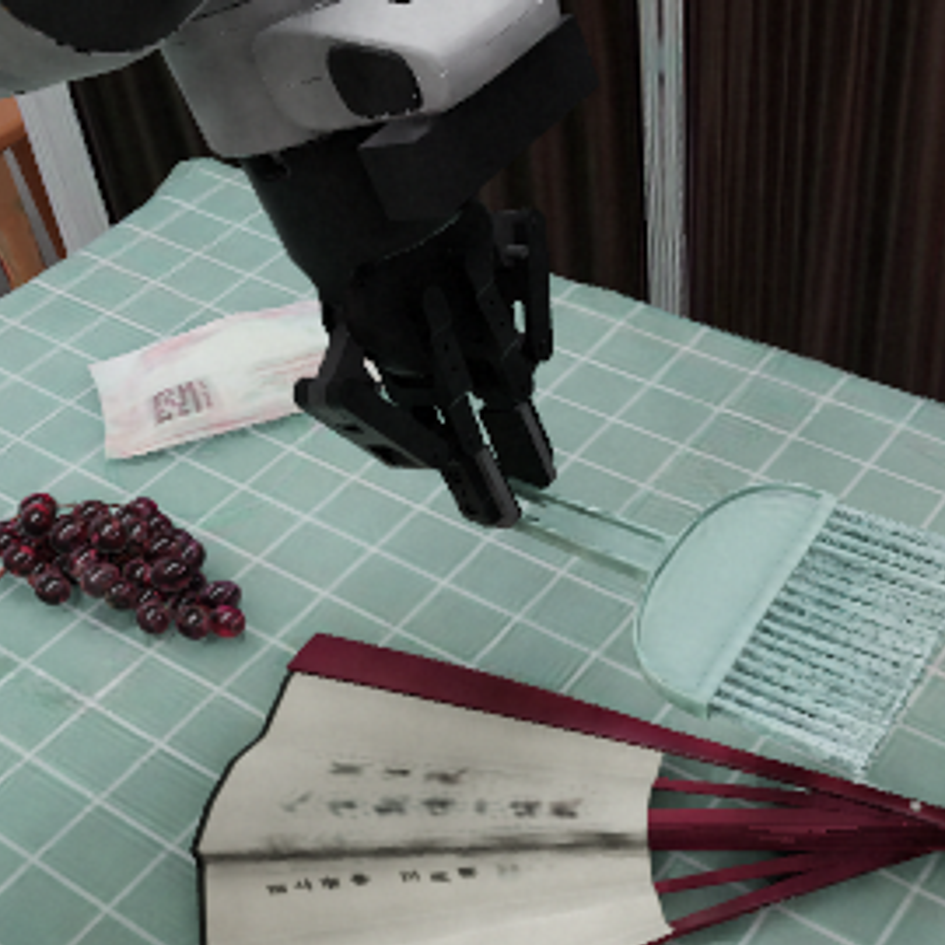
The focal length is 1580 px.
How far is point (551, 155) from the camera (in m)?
1.334
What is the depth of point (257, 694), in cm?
76.0
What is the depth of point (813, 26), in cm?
102.7
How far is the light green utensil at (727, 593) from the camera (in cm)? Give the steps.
True size ≈ 16.9 cm
Edges: (518, 519), (928, 664)
Apparent size = √((928 − 518)² + (664 − 519)²) = 435 px
Distance = focal length × true size / apparent size = 1580 × 16.9 / 435 = 61.4 cm
